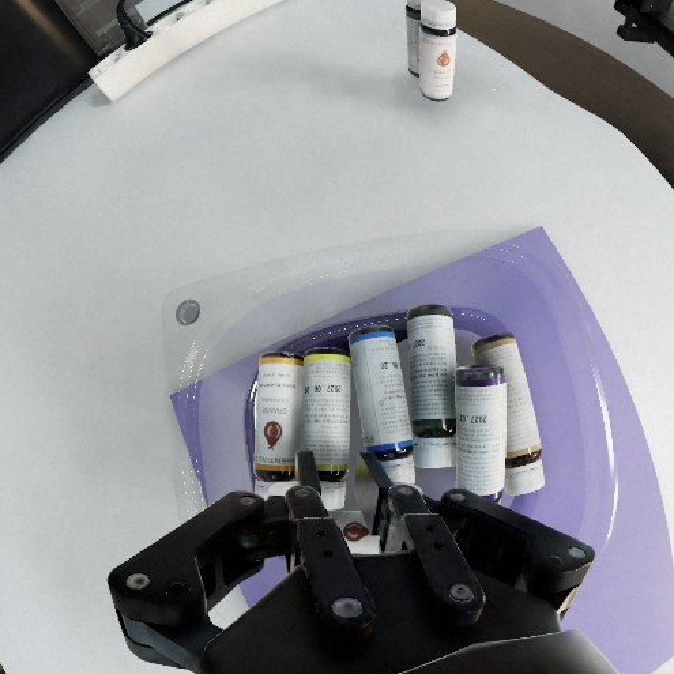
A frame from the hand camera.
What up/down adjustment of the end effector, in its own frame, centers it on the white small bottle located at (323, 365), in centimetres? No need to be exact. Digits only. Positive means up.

5

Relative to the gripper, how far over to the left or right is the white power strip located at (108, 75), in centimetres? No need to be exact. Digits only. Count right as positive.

-21

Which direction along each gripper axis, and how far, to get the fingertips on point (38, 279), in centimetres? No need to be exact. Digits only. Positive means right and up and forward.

[-25, 11, 15]

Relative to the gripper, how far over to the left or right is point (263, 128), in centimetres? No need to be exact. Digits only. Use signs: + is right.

-4

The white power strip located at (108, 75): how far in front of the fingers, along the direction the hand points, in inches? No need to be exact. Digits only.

8

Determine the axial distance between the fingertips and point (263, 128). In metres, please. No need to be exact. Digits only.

0.13

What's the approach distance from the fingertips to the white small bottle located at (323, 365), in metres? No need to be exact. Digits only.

0.02

